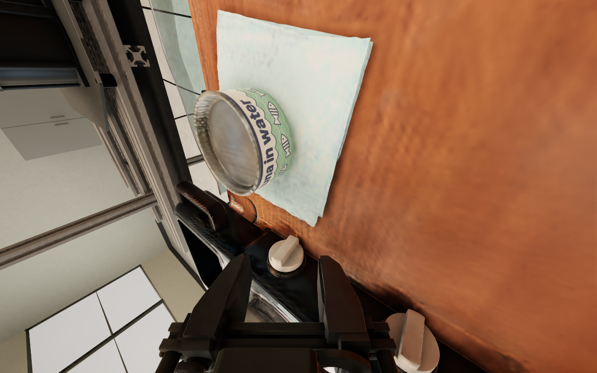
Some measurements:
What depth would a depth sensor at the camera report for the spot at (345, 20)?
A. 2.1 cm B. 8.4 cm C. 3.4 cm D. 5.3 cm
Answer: B
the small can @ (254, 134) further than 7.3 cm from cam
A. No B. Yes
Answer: B
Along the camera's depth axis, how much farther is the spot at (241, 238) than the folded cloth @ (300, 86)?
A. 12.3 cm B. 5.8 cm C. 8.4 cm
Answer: C
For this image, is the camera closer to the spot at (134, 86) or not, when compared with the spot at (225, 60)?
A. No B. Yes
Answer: A
